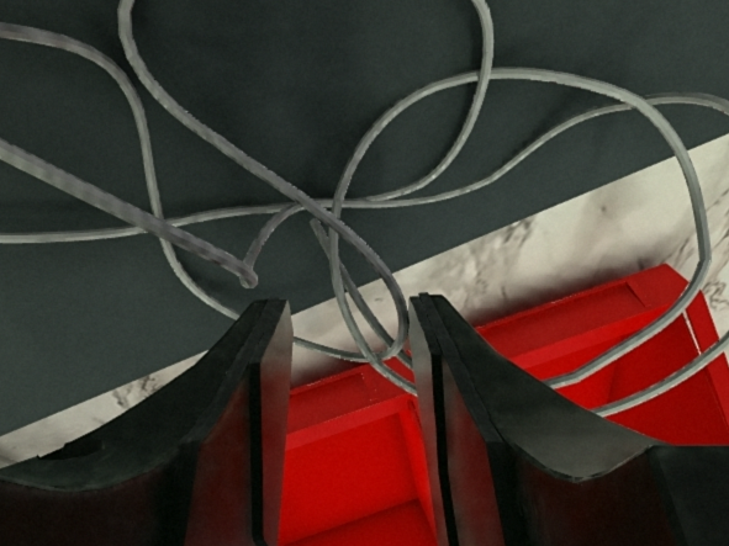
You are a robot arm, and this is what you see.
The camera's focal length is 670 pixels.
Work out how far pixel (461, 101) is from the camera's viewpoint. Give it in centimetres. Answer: about 16.2 cm
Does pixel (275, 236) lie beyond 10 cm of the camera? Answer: yep
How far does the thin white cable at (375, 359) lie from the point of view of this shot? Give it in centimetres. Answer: about 16.2 cm
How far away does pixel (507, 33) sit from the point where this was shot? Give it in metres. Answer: about 0.152 m
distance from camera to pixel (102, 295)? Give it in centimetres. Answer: about 17.2 cm
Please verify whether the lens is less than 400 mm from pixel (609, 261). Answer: yep
